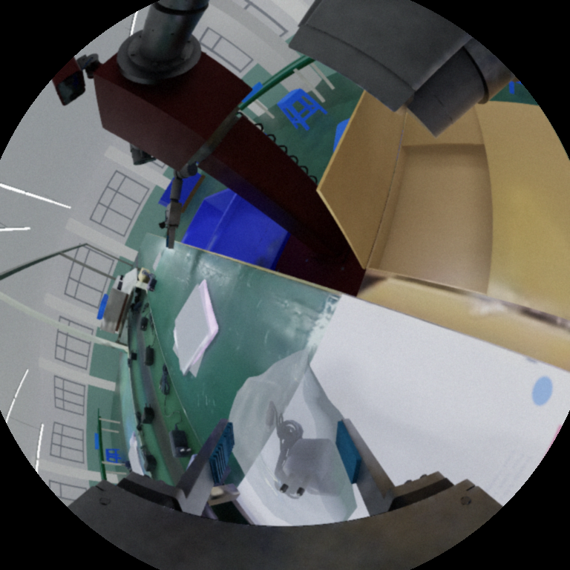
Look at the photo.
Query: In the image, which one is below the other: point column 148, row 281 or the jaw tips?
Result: The jaw tips
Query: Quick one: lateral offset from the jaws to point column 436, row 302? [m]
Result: Right 0.153 m
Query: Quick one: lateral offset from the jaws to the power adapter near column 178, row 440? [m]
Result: Left 0.222 m
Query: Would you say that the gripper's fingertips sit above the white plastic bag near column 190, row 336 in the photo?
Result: No
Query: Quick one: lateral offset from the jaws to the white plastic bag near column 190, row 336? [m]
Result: Left 0.194 m
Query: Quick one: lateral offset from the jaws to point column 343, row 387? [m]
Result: Right 0.055 m
